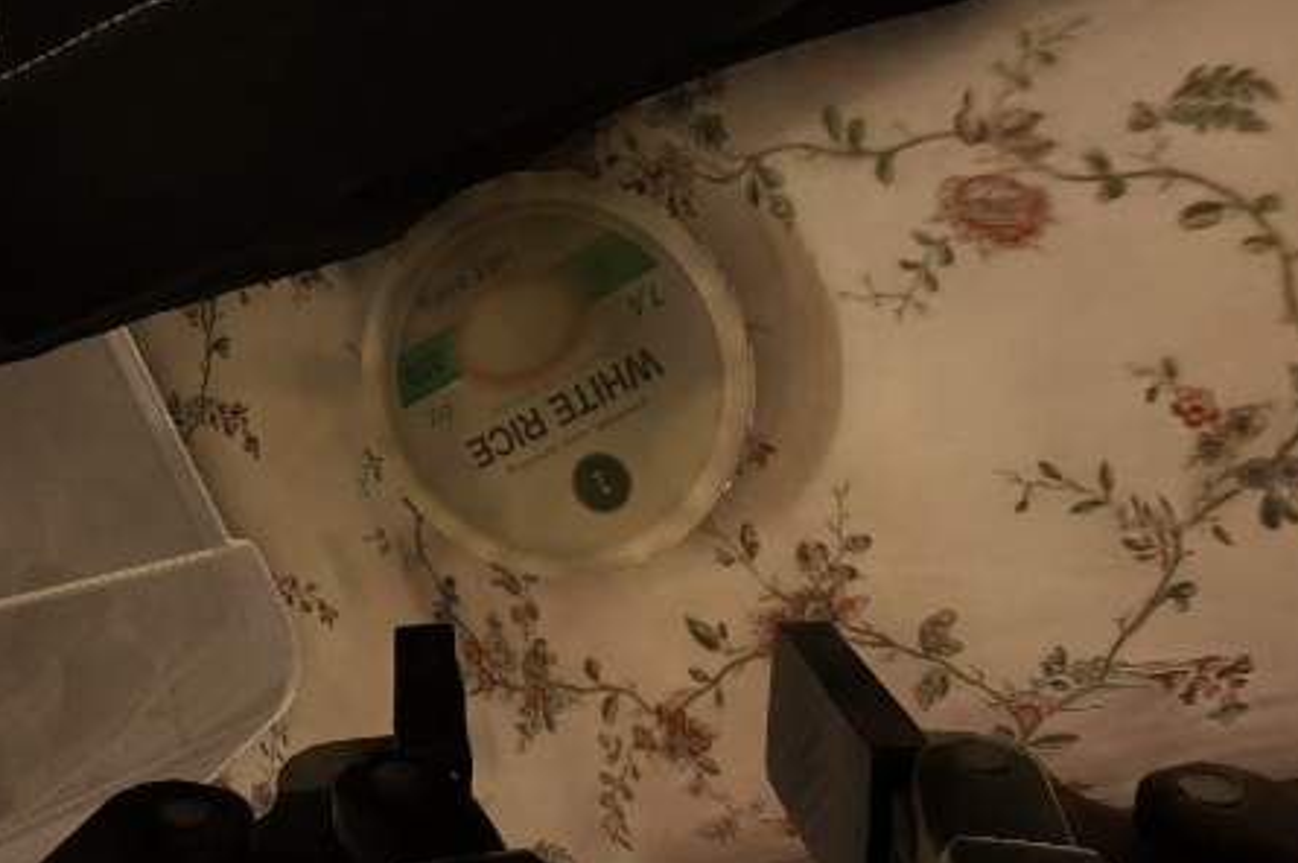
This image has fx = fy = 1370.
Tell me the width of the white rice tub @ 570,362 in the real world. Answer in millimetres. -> 125
